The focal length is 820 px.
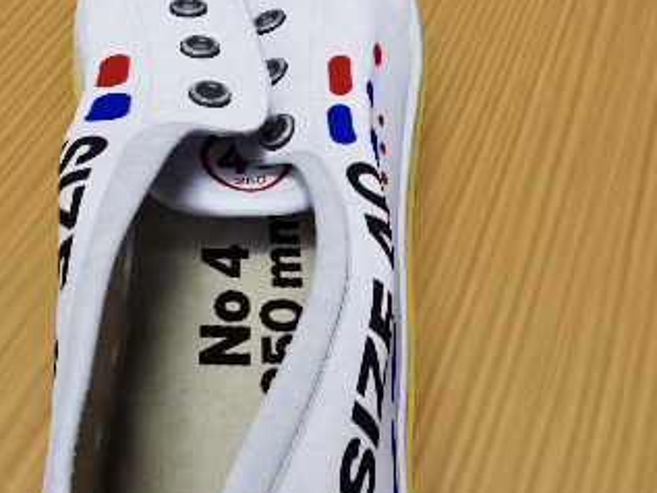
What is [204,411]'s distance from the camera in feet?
0.525

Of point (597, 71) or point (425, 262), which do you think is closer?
point (425, 262)

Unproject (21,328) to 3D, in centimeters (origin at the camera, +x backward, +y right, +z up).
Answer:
(-19.1, -7.3, -2.0)

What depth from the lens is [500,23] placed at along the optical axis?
26.8 cm

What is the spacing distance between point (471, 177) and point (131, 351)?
10.6cm

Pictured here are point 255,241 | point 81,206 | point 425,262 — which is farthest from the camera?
point 425,262

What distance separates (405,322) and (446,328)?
0.037m

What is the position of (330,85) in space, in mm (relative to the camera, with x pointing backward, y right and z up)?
(-177, 0, 33)

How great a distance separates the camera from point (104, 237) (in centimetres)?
12.4

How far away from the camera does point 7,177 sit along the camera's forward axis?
22.0 centimetres

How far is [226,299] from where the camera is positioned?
17.6 centimetres

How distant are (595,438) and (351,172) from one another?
8.1 cm

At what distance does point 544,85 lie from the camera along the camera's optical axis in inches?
9.88

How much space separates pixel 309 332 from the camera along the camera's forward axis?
0.413 feet

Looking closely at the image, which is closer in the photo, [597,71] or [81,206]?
[81,206]

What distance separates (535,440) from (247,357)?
66mm

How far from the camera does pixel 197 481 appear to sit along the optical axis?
15.1 centimetres
